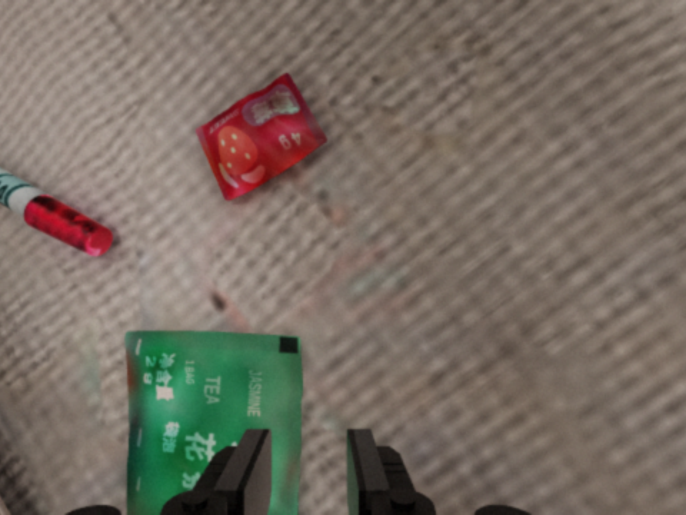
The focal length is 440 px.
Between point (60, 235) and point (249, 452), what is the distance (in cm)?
16.7

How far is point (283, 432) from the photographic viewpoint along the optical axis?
0.20 metres

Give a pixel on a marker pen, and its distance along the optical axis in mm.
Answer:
(13, 188), 219 mm

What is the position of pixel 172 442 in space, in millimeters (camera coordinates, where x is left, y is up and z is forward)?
(82, -88, 206)

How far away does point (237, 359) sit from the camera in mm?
204

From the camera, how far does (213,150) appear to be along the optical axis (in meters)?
0.21

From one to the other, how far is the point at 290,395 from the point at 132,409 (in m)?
0.08

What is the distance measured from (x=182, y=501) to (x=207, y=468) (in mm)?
28

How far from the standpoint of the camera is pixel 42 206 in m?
0.21

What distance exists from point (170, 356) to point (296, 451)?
2.95 inches

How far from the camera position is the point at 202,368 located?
0.675 ft

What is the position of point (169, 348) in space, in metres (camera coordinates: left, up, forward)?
(0.086, -0.044, 0.211)

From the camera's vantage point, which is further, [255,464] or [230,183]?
[230,183]

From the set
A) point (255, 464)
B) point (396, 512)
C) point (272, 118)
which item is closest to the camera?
point (396, 512)

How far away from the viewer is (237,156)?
0.20 metres

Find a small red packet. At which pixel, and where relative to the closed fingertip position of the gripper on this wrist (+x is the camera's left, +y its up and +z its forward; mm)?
(247, 136), offset (35, 116, 81)

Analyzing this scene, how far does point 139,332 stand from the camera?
0.704ft

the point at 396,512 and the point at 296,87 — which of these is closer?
the point at 396,512

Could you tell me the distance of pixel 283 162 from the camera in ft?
0.67
